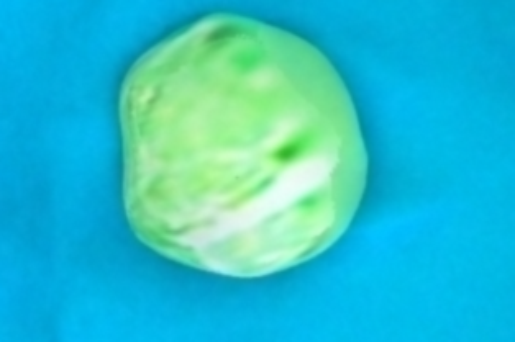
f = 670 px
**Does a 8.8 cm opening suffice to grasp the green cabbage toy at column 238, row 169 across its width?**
yes

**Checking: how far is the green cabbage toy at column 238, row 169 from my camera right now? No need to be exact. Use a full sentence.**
Measured from the camera, the green cabbage toy at column 238, row 169 is 14 cm away.

